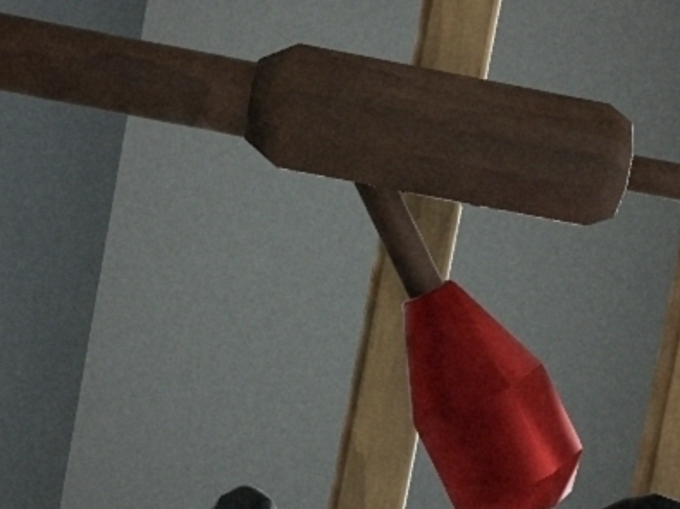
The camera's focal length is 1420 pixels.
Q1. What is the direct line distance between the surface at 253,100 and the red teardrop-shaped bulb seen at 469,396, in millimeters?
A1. ~37 mm

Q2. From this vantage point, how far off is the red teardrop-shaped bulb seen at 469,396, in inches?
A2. ~5.7 in

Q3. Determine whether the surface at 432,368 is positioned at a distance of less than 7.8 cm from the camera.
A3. No

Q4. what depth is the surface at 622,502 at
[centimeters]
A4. ~14.7 cm

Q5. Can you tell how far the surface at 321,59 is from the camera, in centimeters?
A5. ~14.7 cm

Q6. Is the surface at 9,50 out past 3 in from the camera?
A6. Yes

